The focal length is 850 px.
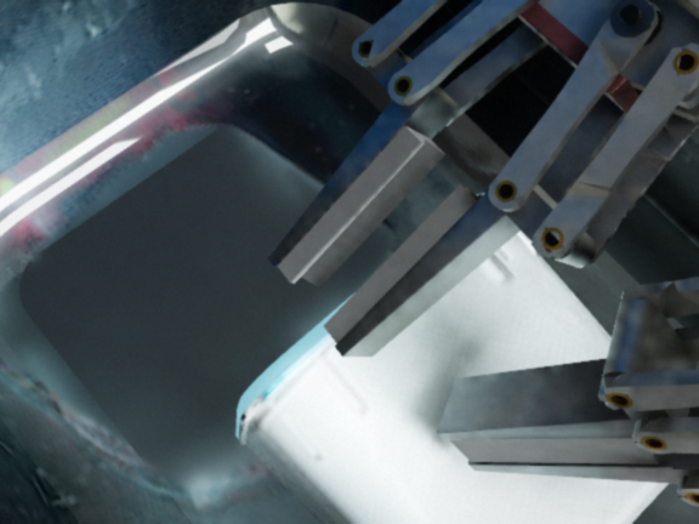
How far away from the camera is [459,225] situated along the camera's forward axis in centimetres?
24.3

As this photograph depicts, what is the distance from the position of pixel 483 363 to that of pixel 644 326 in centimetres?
8.9

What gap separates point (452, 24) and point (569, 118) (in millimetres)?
67

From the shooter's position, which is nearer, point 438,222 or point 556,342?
point 438,222

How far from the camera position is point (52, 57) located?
370 millimetres

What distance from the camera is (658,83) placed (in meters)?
0.22

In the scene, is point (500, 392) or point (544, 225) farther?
point (500, 392)

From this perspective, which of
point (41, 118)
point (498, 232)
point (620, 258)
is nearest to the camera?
point (498, 232)

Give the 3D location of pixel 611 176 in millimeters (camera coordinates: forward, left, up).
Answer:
(219, -66, 22)

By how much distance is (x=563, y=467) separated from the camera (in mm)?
248

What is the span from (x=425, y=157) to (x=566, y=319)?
0.269 feet

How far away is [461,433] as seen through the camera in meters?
0.26

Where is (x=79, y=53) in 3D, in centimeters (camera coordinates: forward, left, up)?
(37.9, 12.3, 9.5)

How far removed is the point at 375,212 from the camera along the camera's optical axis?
0.27 metres

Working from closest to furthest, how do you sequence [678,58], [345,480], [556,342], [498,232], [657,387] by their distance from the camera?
[657,387], [678,58], [498,232], [345,480], [556,342]

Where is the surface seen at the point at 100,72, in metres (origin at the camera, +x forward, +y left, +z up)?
(0.393, 0.118, 0.090)

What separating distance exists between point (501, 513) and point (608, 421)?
0.07m

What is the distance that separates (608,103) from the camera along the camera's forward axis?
24.8 cm

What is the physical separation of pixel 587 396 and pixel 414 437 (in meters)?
0.07

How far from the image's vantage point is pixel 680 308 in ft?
0.69

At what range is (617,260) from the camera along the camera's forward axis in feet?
1.36

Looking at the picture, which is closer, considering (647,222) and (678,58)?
(678,58)

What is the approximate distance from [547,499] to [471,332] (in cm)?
6.0
